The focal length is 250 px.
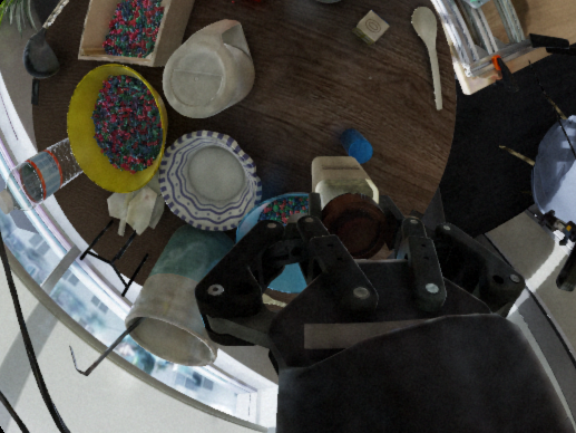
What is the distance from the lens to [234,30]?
0.764 feet

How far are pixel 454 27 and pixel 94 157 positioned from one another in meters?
0.745

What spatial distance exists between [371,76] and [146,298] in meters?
0.393

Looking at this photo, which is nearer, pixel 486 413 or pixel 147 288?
pixel 486 413

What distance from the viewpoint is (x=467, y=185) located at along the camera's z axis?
4.703ft

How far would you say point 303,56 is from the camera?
27.2 cm

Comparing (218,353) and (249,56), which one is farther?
(218,353)

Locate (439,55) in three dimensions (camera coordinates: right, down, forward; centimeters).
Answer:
(20.2, -21.9, 25.2)

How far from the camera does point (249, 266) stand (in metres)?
0.096

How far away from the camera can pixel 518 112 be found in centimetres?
110.9

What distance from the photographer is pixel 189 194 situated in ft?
1.200

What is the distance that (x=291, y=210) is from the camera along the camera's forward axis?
1.195 feet

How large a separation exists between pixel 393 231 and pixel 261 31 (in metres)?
0.282

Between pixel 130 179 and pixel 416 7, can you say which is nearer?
pixel 416 7

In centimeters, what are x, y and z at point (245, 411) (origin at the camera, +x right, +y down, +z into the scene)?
(-26.8, 114.3, 118.2)

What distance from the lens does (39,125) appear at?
30.6cm

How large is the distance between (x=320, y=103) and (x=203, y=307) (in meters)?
0.293
